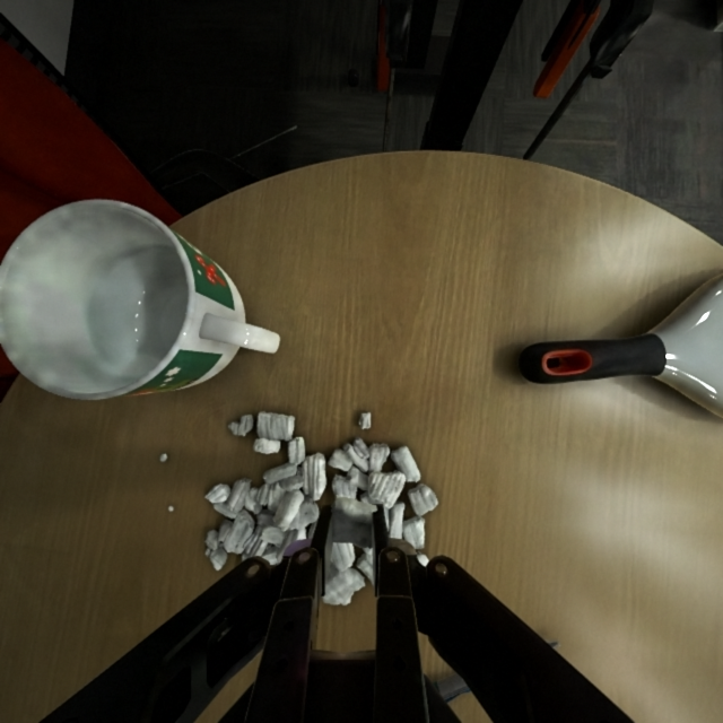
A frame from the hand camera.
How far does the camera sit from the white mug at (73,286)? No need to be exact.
17 cm.

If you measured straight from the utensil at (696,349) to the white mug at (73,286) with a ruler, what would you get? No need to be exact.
Around 48 cm, point to point.

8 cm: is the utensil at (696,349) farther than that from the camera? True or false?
True

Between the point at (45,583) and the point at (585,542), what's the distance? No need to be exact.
Looks like 50 cm.

